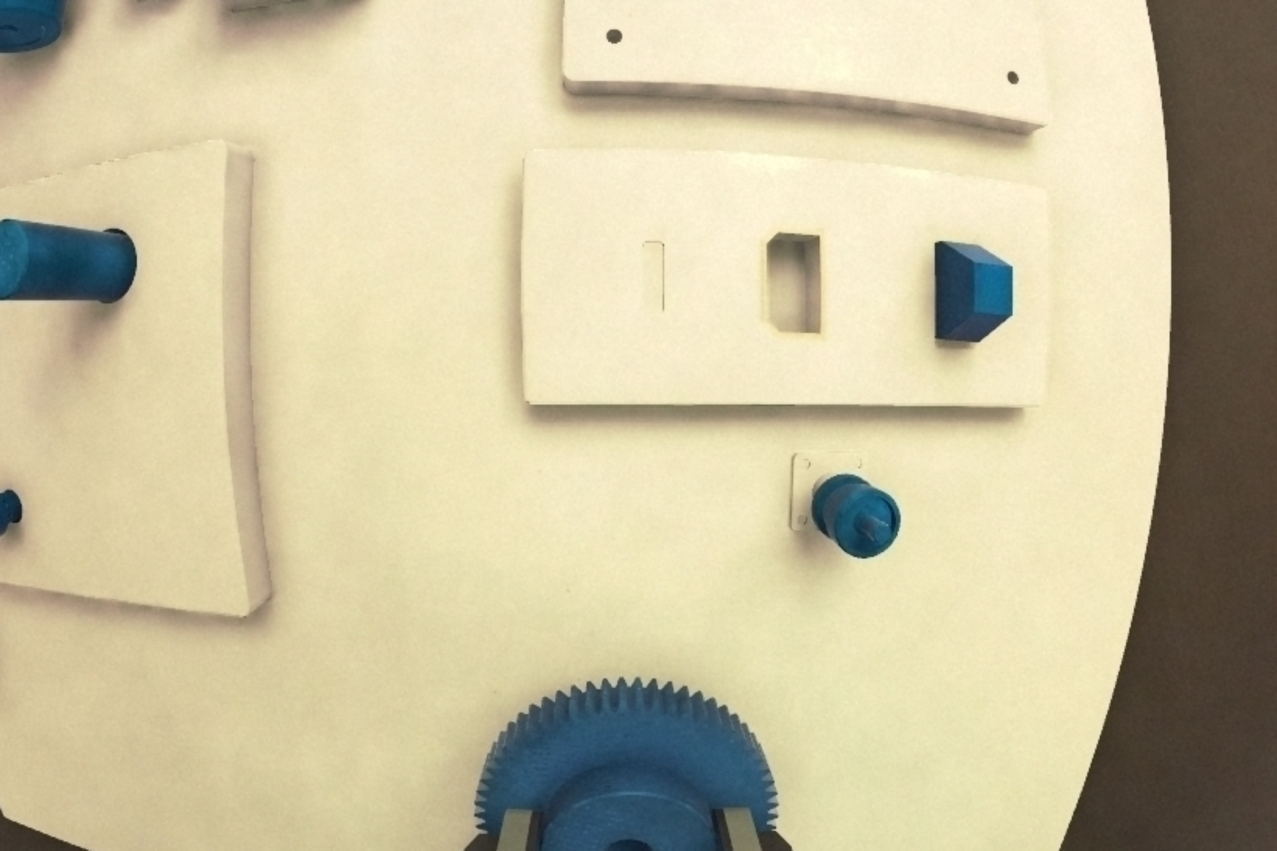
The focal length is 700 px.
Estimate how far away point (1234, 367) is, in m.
0.152
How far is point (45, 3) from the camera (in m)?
0.113
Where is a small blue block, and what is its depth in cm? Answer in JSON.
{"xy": [976, 293], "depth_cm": 11.8}
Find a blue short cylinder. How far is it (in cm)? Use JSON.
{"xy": [45, 252], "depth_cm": 9.9}
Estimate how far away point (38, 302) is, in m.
0.129
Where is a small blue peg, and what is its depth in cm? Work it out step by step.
Position in the image: (868, 518)
Endpoints: (834, 541), (877, 488)
Apparent size = √((877 - 834)² + (541 - 488)²) = 68 px
Real size ≈ 1.3 cm
Distance = focal length × real size / apparent size = 700 × 1.3 / 68 = 13.4 cm
